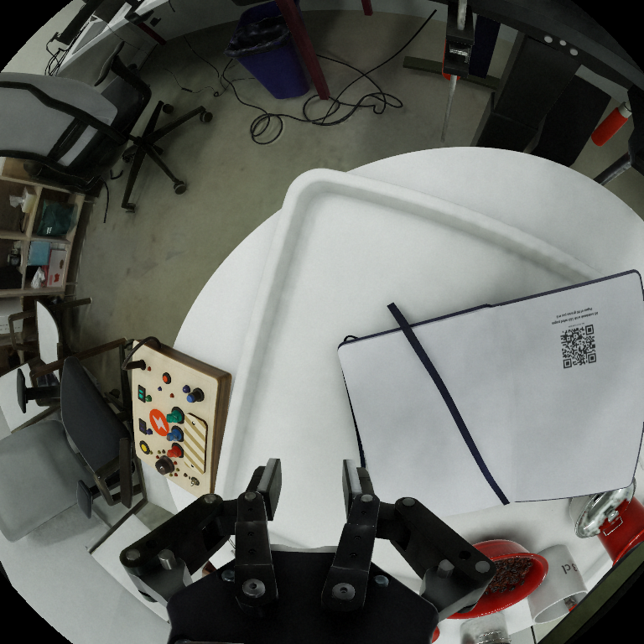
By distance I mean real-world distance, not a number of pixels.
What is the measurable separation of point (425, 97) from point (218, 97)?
1041mm

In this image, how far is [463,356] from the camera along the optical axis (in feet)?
0.707

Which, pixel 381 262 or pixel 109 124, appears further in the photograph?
pixel 109 124

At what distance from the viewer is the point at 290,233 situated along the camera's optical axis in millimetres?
246

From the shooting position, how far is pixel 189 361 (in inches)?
11.76

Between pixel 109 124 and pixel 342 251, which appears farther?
pixel 109 124

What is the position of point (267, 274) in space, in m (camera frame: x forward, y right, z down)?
(0.247, -0.049, -0.043)

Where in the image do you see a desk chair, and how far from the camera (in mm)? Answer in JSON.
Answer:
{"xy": [93, 126], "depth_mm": 597}

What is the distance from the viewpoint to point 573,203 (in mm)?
189

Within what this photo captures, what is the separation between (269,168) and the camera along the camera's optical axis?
1040mm

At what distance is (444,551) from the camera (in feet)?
0.231

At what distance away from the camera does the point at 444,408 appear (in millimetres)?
224

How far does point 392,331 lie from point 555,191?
231 mm

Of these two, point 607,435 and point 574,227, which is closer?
point 607,435

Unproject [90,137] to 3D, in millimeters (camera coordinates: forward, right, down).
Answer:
(673, -932, -743)

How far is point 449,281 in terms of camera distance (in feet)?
0.760

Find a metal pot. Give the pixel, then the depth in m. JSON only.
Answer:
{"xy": [577, 508], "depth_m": 0.176}

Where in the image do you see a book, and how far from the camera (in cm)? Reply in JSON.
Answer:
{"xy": [557, 361], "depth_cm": 17.3}

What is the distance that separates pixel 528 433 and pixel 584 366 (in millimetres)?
80

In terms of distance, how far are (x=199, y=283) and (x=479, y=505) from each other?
1244 millimetres
